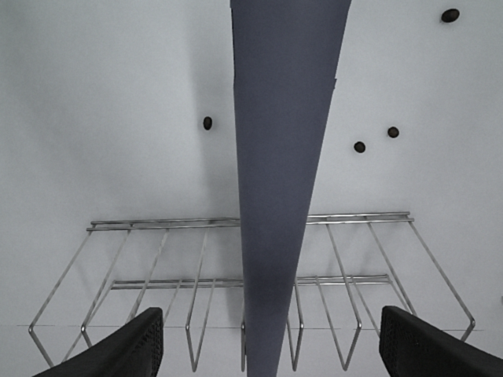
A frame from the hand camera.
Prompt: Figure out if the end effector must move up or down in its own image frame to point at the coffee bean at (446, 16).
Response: up

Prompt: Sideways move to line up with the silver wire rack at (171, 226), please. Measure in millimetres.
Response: 82 millimetres to the left

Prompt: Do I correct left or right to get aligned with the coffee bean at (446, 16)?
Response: right

